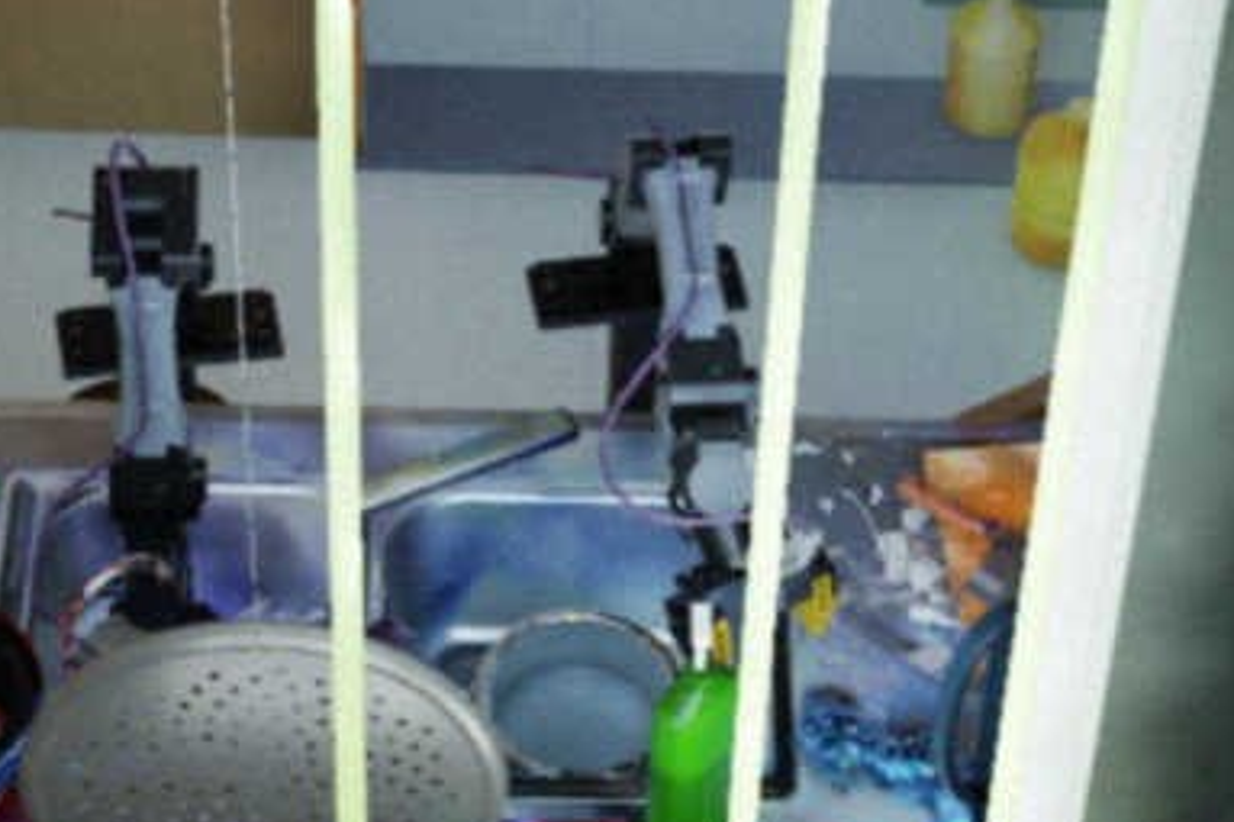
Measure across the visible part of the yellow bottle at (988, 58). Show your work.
Actual size ≈ 11.8 cm
Edge pixels: (947, 54), (1037, 64)
Size in the image = sqrt((1037 - 947)^2 + (64 - 54)^2) = 91 px
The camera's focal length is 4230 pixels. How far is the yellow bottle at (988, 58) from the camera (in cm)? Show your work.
Distance from the camera = focal length * actual size / size in the image = 4230 * 11.8 / 91 = 548.5 cm
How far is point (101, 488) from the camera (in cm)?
396.6
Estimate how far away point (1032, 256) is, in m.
5.46
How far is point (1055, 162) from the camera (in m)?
5.36
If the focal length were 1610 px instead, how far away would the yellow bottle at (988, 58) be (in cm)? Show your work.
Distance from the camera = focal length * actual size / size in the image = 1610 * 11.8 / 91 = 208.8 cm
